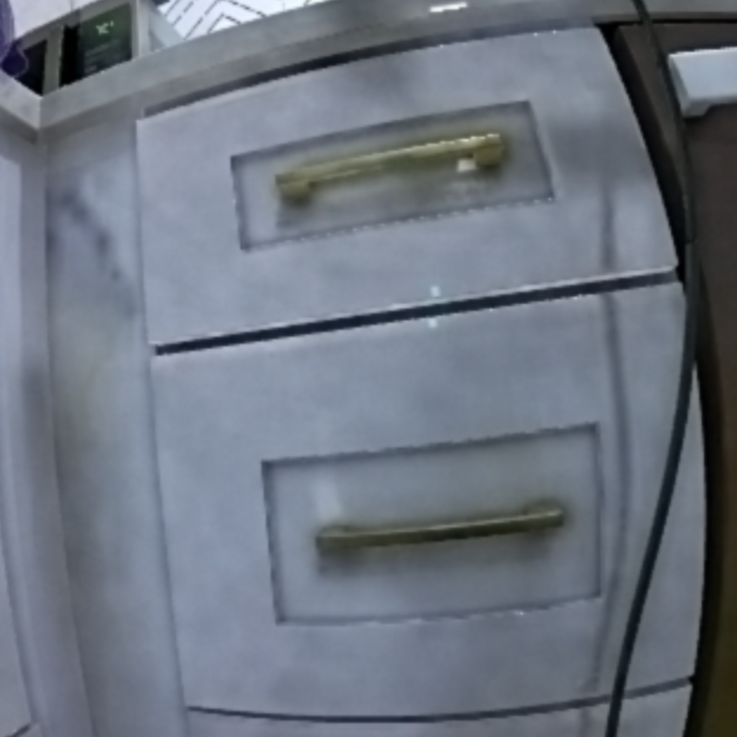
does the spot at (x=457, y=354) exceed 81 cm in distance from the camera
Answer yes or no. no
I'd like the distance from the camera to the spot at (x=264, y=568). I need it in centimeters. 35
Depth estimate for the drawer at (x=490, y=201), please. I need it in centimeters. 35
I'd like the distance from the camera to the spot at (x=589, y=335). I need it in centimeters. 34
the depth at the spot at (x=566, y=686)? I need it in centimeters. 32
